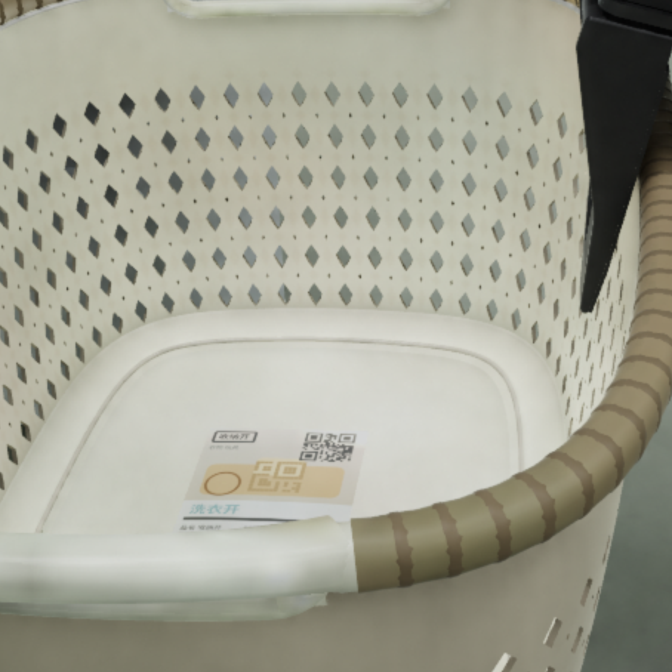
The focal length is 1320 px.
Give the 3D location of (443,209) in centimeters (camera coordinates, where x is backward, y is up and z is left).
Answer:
(-50.4, 4.8, -4.1)

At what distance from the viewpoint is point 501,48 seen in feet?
1.52

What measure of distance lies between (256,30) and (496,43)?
0.288 ft

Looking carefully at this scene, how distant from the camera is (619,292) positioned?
1.239 ft

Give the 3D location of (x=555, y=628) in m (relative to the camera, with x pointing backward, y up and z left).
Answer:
(-0.278, -0.062, -0.046)

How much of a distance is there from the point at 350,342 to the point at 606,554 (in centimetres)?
23.8

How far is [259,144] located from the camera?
19.89 inches

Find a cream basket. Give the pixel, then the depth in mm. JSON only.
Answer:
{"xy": [361, 484], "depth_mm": 448}

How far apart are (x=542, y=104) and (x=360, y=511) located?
0.509 feet

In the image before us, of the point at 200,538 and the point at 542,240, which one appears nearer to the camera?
the point at 200,538

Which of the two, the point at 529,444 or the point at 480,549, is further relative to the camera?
the point at 529,444

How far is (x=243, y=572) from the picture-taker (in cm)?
22.1

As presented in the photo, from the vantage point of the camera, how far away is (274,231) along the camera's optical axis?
1.715 feet

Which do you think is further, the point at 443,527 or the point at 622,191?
the point at 622,191

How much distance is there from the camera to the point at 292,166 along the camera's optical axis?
1.667 feet

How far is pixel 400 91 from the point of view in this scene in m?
0.94

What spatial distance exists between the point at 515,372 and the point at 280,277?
0.340 feet

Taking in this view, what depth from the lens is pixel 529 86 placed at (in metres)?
0.46
